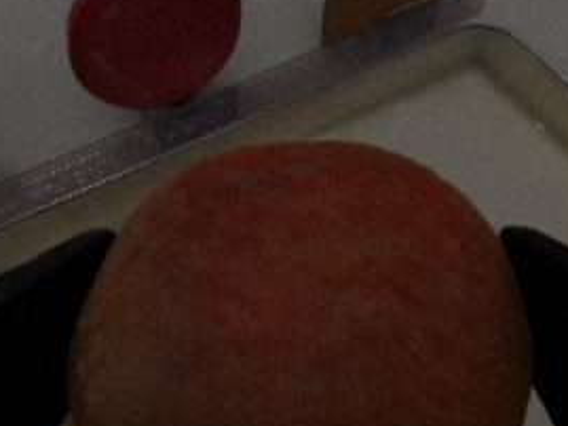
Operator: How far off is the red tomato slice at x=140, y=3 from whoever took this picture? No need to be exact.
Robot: 7 in
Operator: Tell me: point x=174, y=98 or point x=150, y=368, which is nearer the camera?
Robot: Point x=150, y=368
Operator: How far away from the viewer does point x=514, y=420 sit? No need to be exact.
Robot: 3 in
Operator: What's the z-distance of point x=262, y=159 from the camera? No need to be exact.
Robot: 4 in
